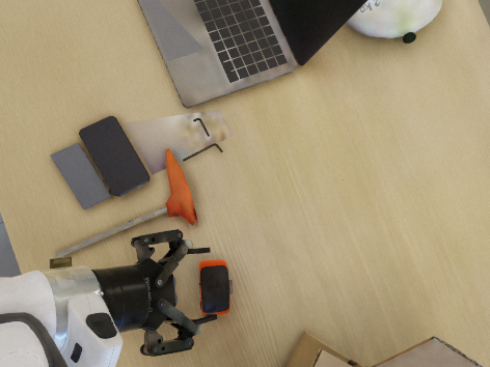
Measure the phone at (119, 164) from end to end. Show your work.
Physical size ≈ 11.9 cm
Endpoints: (95, 122), (133, 189)
Size in pixels = √((133 − 95)² + (189 − 122)²) = 77 px
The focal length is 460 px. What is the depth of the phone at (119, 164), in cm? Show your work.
Distance = focal length × physical size / size in pixels = 460 × 11.9 / 77 = 71.1 cm
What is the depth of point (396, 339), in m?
0.757
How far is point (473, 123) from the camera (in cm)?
85.6
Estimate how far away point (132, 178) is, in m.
0.697
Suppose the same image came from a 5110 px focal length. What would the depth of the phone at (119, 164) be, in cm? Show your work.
Distance = focal length × physical size / size in pixels = 5110 × 11.9 / 77 = 789.7 cm
